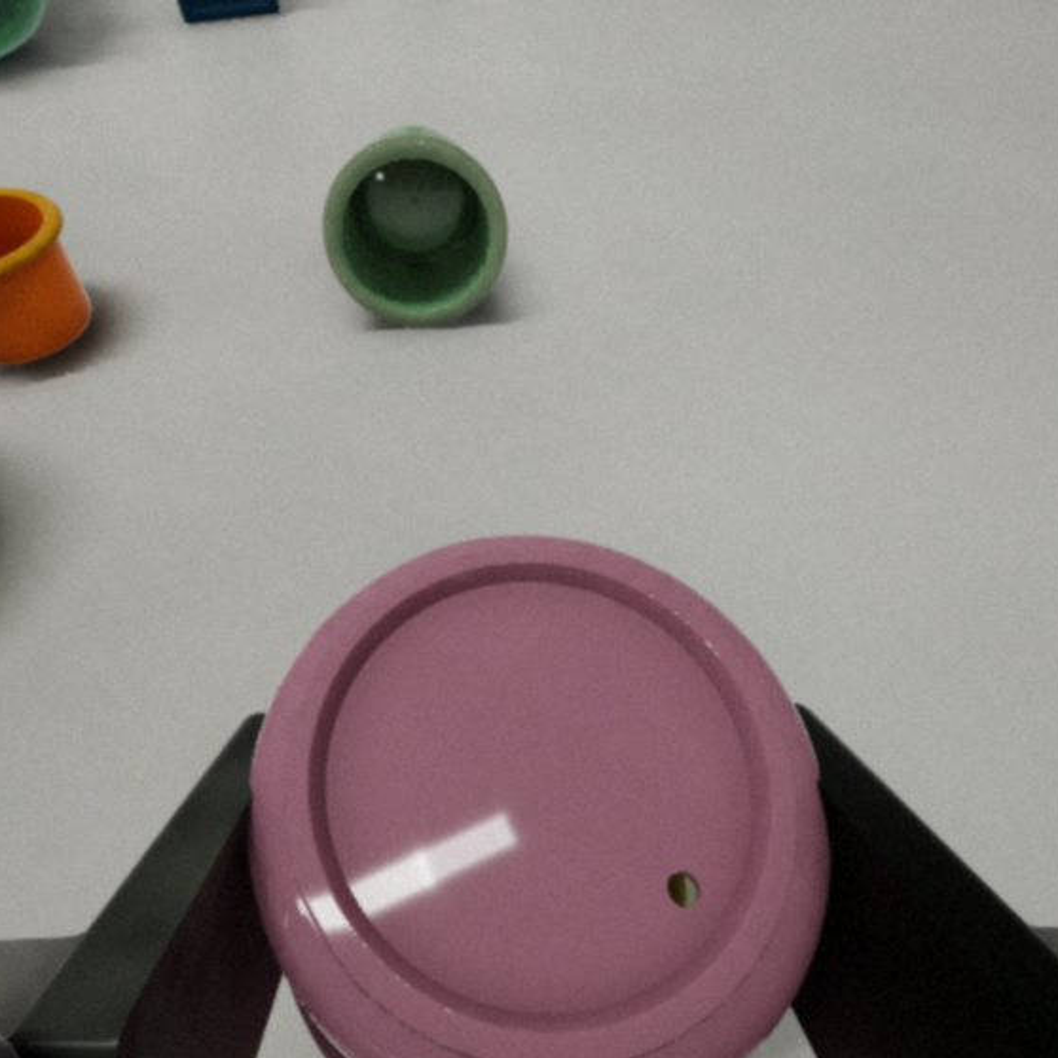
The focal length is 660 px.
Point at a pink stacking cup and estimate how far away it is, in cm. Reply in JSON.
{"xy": [414, 806], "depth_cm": 5.3}
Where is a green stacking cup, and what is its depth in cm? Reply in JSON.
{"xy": [419, 264], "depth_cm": 23.5}
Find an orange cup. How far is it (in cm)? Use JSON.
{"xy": [2, 310], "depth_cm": 18.8}
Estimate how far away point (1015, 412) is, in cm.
19.7
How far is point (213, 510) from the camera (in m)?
0.173
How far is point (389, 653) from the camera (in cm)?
6.1
